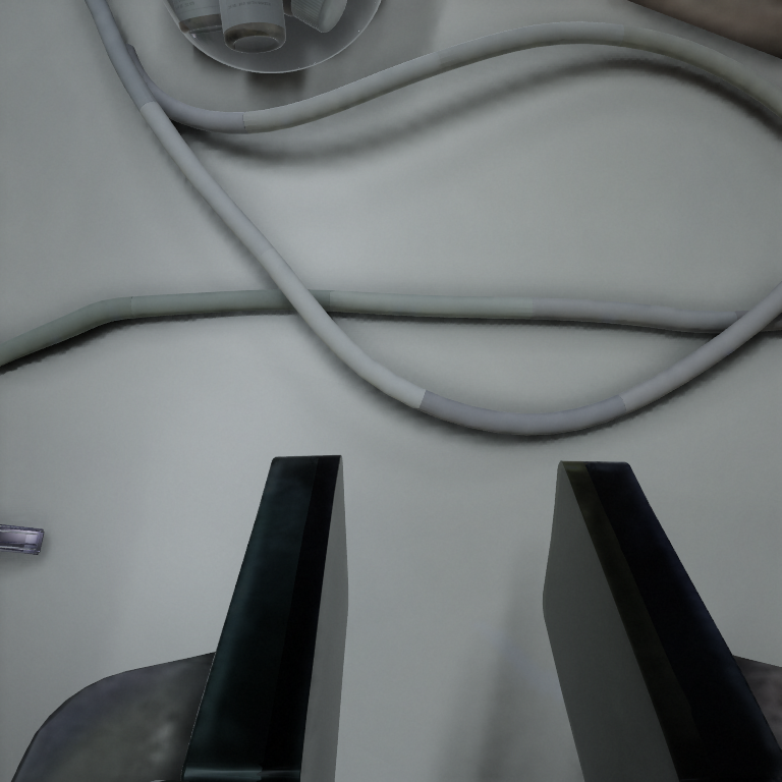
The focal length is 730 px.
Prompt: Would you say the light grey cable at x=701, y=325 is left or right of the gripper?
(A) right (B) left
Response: (A) right

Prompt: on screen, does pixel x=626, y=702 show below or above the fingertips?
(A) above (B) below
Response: (B) below

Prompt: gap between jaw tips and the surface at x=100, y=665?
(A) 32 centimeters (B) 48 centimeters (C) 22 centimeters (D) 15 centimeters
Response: (C) 22 centimeters

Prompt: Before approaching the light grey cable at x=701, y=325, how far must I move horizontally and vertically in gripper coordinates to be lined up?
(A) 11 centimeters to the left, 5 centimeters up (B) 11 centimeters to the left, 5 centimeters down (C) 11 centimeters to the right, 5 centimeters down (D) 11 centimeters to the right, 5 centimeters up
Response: (C) 11 centimeters to the right, 5 centimeters down

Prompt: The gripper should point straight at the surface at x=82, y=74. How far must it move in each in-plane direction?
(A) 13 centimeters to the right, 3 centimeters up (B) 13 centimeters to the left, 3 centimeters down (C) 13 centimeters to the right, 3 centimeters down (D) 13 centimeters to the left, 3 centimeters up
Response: (D) 13 centimeters to the left, 3 centimeters up

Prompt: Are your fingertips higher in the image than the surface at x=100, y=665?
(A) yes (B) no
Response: (A) yes

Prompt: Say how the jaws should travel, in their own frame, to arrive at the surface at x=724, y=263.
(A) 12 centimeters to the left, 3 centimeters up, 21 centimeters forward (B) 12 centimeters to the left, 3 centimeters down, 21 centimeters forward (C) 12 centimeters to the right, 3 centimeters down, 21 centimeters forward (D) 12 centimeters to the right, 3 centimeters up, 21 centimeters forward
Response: (C) 12 centimeters to the right, 3 centimeters down, 21 centimeters forward

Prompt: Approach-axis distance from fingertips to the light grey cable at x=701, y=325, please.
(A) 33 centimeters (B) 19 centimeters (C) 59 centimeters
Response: (B) 19 centimeters

